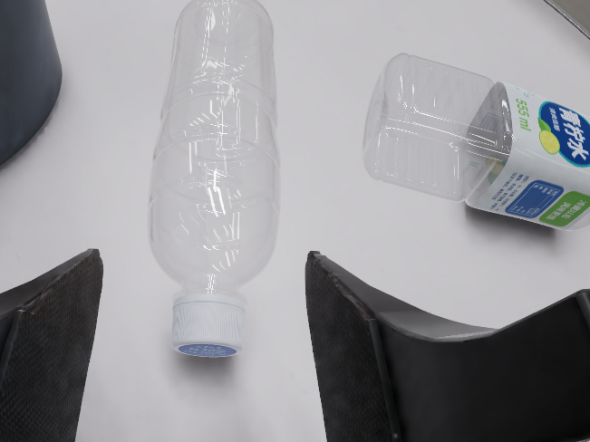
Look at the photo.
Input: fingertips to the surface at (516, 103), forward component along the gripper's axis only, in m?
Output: The forward offset of the surface at (516, 103) from the gripper's fingertips along the approach axis is 0.102 m.
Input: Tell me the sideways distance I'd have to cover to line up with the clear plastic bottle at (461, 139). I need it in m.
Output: Laterally, the clear plastic bottle at (461, 139) lies away from the gripper tips by 0.126 m right.
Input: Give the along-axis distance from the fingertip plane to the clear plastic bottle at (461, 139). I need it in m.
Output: The gripper's remaining advance to be level with the clear plastic bottle at (461, 139) is 0.081 m.
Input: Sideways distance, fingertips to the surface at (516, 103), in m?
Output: Measured sideways from the fingers, the position of the surface at (516, 103) is 0.168 m right.
